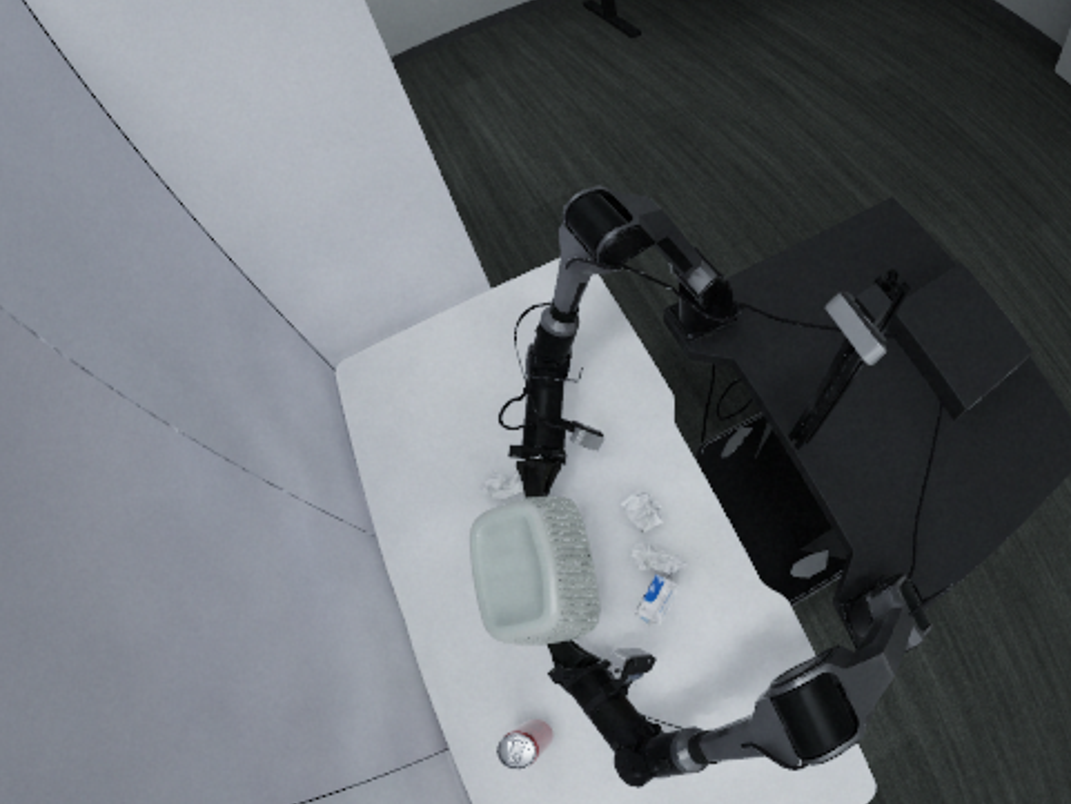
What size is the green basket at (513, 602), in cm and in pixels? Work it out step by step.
Physical size: about 16.2 cm
Opposite edges: (474, 582), (592, 561)
Size in the image = sqrt((592 - 474)^2 + (582 - 561)^2) = 120 px
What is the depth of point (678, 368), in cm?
179.5
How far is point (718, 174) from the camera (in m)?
2.174
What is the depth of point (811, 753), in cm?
36.1
